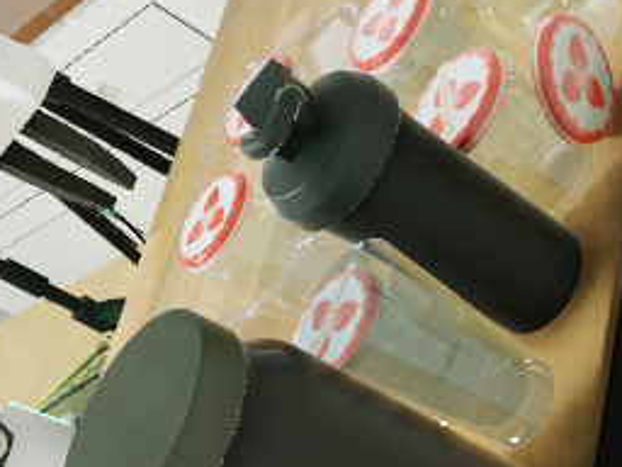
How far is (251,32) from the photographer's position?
4.943 ft

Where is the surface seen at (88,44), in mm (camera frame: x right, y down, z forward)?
(-343, -292, 2353)

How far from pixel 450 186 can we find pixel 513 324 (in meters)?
0.11

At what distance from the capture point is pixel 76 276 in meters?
3.09

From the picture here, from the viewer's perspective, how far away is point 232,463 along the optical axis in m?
0.68

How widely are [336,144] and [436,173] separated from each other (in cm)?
6.5

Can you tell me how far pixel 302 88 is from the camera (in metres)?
0.82

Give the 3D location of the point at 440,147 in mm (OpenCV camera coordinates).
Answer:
(72, -48, 823)

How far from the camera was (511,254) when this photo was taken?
838 mm

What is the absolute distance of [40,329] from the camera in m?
2.08

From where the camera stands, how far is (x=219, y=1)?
2163 mm

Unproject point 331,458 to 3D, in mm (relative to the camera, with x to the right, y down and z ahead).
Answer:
(10, 105, 691)

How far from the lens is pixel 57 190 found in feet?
3.98

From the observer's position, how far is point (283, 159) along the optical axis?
0.81 m
